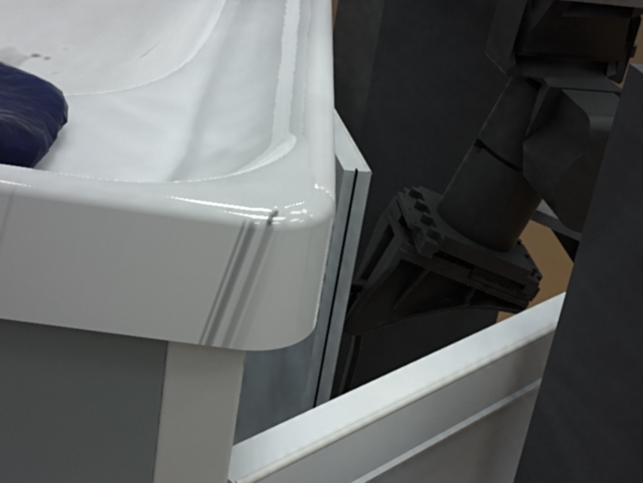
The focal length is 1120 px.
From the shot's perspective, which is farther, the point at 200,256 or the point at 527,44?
the point at 527,44

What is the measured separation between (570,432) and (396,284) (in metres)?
0.29

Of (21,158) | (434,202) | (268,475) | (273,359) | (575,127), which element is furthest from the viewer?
(273,359)

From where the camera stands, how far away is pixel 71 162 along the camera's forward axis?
0.35 m

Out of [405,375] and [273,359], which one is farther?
[273,359]

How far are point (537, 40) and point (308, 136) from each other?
36.0 centimetres

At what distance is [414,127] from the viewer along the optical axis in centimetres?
81.5

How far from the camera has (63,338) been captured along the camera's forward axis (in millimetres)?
312

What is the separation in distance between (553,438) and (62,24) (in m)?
0.52

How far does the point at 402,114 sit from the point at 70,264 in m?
0.55

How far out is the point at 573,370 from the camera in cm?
45.4

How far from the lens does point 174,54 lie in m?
0.65

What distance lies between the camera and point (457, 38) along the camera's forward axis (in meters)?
0.79

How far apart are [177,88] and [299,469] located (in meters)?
0.15

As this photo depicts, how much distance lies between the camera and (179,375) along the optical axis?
317mm

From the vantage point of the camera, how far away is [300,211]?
282mm

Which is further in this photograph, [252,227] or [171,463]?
[171,463]

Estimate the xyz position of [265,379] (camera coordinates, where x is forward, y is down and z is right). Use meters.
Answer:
(0.889, 0.110, -0.044)

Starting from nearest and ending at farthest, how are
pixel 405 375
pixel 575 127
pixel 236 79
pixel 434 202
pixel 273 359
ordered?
1. pixel 236 79
2. pixel 405 375
3. pixel 575 127
4. pixel 434 202
5. pixel 273 359

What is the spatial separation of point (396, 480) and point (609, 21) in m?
0.30

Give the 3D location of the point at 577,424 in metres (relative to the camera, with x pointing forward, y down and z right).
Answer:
(0.447, 0.073, 0.103)

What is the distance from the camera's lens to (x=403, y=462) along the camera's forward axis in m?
0.48

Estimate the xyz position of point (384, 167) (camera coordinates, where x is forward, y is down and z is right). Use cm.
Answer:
(82.5, -5.5, 4.6)
